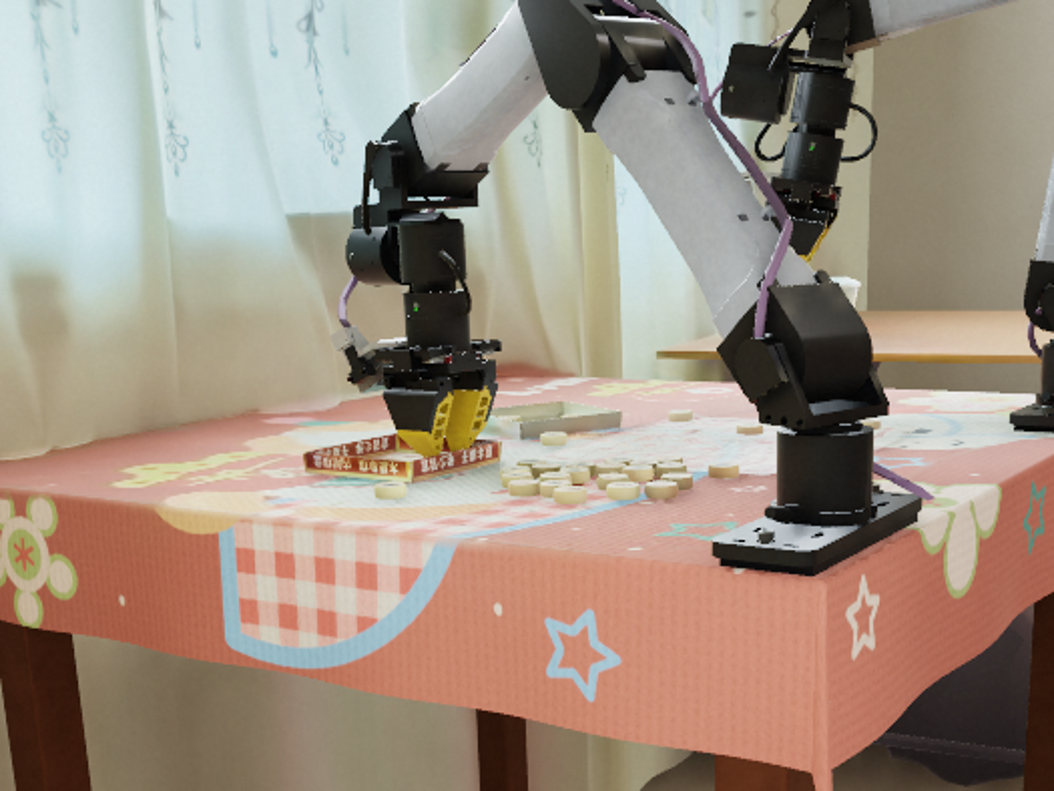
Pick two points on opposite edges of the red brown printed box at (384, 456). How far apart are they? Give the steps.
Real size ≈ 16.4 cm
Opposite edges: (305, 452), (487, 463)
Size in pixels = sqrt((487 - 305)^2 + (463 - 452)^2) = 182 px
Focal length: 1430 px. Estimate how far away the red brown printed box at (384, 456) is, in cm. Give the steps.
Depth = focal length * real size / size in pixels = 1430 * 16.4 / 182 = 128.9 cm
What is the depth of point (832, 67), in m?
1.425
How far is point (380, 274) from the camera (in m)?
1.267
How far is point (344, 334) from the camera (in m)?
1.279
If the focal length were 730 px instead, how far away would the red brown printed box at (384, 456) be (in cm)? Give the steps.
Depth = focal length * real size / size in pixels = 730 * 16.4 / 182 = 65.8 cm
